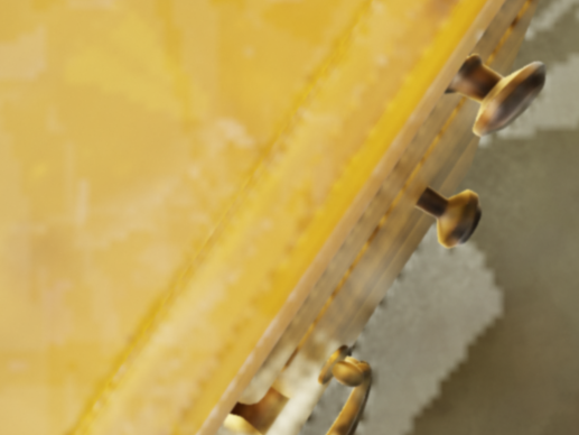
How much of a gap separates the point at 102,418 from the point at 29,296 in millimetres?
22

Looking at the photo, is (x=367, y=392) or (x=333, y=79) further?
(x=367, y=392)

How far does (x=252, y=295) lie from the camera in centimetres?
20.0

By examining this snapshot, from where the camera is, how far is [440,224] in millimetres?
472

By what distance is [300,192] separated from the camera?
0.202 meters

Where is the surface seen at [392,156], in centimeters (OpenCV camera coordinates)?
(1.7, -1.0, 21.5)

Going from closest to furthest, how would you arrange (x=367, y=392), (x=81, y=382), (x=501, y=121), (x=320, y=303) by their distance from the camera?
(x=81, y=382), (x=501, y=121), (x=320, y=303), (x=367, y=392)

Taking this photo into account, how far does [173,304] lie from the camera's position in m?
0.199

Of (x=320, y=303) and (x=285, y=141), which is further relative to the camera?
(x=320, y=303)

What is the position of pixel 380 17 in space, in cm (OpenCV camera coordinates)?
(1.5, -3.2, 20.6)

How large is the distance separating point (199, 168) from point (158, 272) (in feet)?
0.058

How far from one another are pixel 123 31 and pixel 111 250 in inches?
1.38

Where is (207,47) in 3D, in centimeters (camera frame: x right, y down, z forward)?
(-1.3, -2.7, 20.6)

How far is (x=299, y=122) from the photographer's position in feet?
0.666

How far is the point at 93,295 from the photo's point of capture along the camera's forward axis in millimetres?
199

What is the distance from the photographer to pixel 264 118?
20.3 centimetres

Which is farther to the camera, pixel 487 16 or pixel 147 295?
pixel 487 16

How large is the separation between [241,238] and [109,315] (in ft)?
0.077

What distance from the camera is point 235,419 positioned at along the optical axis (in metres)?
0.480

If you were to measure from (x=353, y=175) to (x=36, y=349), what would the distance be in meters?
0.056

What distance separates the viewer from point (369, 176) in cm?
20.7

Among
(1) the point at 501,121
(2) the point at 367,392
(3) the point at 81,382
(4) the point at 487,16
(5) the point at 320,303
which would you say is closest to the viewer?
(3) the point at 81,382
